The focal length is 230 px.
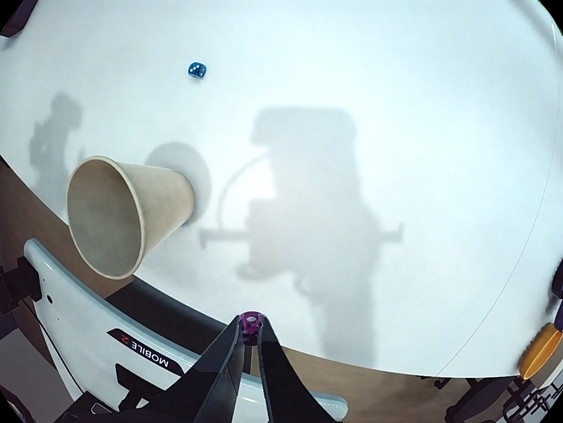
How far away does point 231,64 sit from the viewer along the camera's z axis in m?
0.171

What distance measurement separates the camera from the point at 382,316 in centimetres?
21.3

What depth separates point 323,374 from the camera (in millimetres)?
1152

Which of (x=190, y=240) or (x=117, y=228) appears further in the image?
(x=190, y=240)

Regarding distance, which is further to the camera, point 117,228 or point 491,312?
point 491,312

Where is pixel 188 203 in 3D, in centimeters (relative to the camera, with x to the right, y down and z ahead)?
(-7.7, -0.7, 17.8)

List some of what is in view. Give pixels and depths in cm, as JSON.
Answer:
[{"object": "purple die", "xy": [249, 332], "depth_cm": 9.0}]

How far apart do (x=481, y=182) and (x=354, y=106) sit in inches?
6.32

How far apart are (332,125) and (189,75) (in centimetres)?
13.8

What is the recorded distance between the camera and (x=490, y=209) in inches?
7.16

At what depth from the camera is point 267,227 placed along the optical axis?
0.652 ft

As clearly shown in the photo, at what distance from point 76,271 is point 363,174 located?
1.837 m

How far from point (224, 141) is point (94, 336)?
15.30 inches

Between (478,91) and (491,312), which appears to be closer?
(478,91)

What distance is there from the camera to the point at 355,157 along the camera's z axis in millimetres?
183

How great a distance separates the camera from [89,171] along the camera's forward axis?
0.368 ft

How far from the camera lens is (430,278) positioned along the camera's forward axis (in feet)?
0.662

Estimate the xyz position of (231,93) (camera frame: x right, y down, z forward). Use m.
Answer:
(-0.043, -0.101, 0.177)
